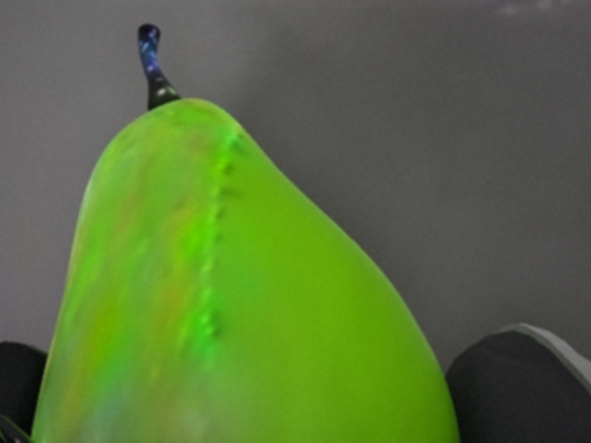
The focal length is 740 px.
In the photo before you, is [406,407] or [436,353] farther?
[436,353]

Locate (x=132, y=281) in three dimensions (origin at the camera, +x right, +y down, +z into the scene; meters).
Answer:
(-0.021, 0.008, 0.094)

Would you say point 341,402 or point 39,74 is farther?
point 39,74

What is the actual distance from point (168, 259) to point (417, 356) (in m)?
0.035

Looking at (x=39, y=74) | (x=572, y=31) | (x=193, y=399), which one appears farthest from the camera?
(x=39, y=74)

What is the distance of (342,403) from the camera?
0.084 meters

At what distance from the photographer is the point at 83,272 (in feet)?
0.335

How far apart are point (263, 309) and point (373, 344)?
0.014 m

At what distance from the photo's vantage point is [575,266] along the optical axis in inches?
5.98

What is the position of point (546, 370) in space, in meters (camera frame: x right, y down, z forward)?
(0.035, 0.021, 0.101)

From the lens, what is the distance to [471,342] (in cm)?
15.8

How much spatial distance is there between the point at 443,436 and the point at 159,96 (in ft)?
0.223

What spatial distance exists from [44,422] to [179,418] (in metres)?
0.023

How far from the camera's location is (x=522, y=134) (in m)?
0.152

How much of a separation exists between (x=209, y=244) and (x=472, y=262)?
7.9 cm

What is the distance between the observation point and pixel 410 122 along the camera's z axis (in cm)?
15.7

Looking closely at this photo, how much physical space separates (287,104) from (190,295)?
0.081 metres

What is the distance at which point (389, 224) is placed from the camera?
0.524ft

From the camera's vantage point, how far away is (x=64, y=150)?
0.573 ft

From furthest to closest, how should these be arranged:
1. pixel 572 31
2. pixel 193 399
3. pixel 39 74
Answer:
1. pixel 39 74
2. pixel 572 31
3. pixel 193 399

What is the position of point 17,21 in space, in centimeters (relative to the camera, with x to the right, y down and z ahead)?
(-6.6, -4.7, 17.5)

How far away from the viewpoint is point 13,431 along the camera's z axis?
0.074 m
